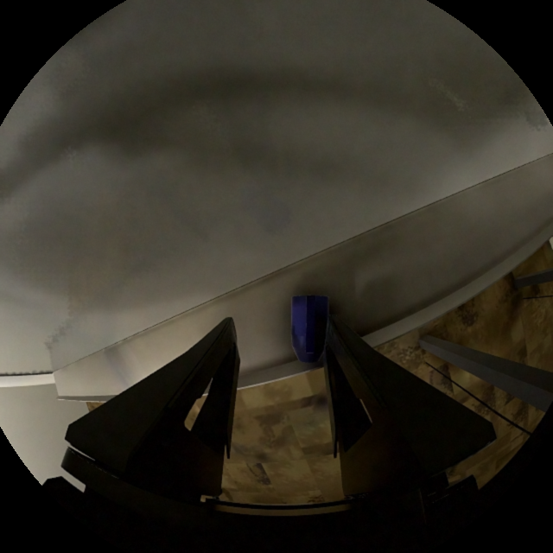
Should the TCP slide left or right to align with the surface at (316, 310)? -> right
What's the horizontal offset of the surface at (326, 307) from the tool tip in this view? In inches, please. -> right 1
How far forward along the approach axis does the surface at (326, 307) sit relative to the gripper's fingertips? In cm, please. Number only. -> 1
